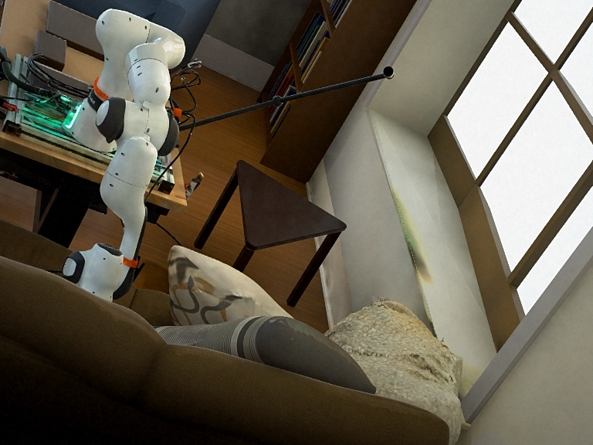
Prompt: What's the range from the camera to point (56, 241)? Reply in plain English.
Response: The distance from the camera to point (56, 241) is 3.06 m.

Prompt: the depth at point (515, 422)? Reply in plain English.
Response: Relative to the camera, point (515, 422) sits at a depth of 2.89 m.

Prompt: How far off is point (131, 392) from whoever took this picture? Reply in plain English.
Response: The camera sees point (131, 392) at a depth of 2.15 m.

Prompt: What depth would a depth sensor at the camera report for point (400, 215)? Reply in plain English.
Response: From the viewpoint of this photo, point (400, 215) is 4.25 m away.

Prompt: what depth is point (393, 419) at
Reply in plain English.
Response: The depth of point (393, 419) is 2.30 m.

